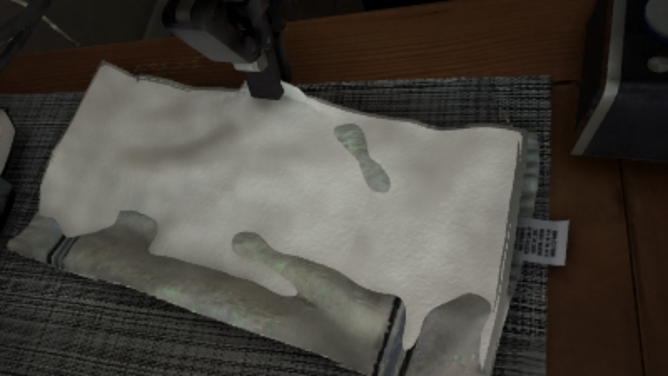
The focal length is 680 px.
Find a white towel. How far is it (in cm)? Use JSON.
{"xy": [436, 214], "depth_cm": 36.8}
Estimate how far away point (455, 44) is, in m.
0.450
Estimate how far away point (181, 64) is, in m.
0.530
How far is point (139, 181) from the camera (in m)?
0.443
